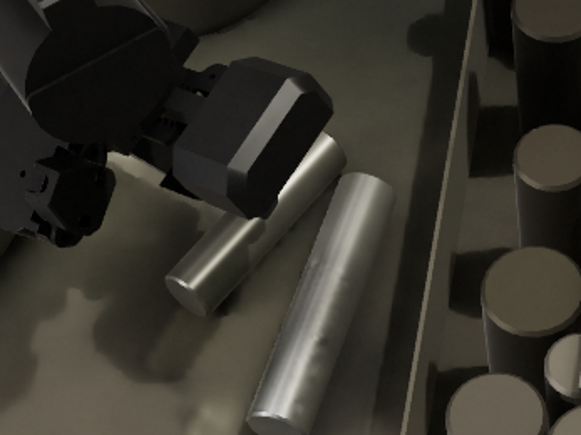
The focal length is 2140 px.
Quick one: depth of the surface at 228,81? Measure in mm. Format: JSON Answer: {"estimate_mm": 873}
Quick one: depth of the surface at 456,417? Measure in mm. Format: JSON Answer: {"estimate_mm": 836}
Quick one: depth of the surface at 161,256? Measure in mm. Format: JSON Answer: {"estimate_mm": 1009}
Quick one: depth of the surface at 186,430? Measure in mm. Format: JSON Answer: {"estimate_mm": 957}
